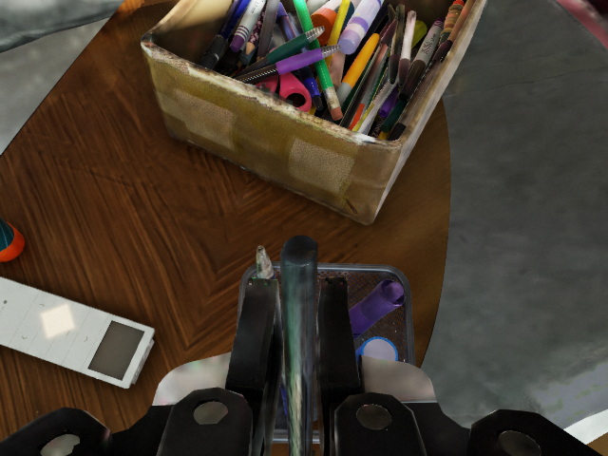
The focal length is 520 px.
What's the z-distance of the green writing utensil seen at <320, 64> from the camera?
~424 mm
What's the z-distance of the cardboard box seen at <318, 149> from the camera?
~372 mm
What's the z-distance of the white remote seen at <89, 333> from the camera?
~371 mm
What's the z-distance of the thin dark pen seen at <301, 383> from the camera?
~134 mm
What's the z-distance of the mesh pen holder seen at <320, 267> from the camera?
~305 mm
